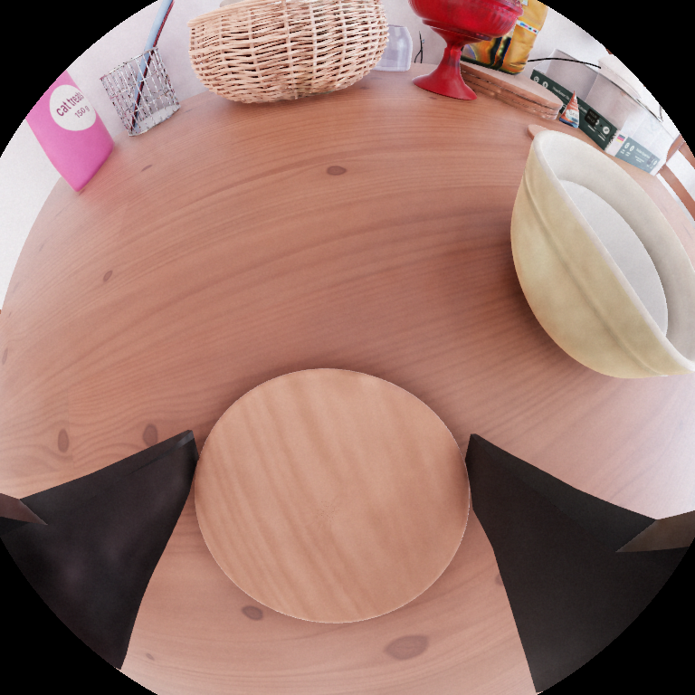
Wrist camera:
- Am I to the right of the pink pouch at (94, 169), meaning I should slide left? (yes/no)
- yes
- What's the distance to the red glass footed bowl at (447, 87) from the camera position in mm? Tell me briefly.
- It's 186 millimeters away.
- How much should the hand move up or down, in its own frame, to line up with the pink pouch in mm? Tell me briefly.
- Jog 199 millimeters up.
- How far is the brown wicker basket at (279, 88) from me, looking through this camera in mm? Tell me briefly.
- Maybe 154 millimeters.
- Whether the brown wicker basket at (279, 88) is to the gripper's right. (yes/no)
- no
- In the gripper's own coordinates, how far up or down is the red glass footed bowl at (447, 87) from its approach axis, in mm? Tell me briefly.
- The gripper should go 270 millimeters up.
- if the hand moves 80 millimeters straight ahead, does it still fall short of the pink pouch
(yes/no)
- yes
